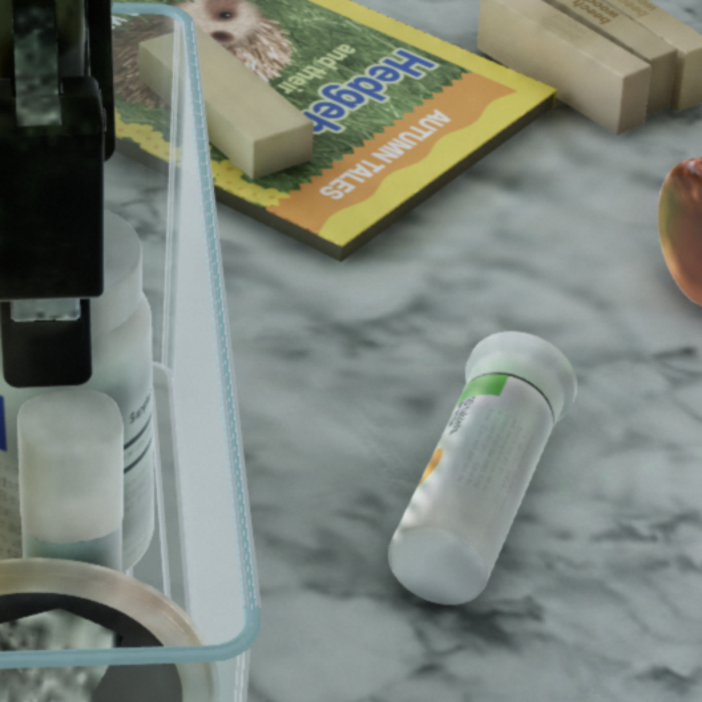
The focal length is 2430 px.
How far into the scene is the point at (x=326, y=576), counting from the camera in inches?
26.9 inches.
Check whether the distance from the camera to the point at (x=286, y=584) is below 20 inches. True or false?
False.
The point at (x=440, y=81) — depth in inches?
34.7 inches.
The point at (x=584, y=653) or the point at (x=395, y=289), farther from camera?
The point at (x=395, y=289).
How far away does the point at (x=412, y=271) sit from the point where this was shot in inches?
31.5 inches.
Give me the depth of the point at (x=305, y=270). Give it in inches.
31.4 inches.
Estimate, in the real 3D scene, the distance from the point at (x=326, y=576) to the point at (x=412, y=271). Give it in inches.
5.9 inches.
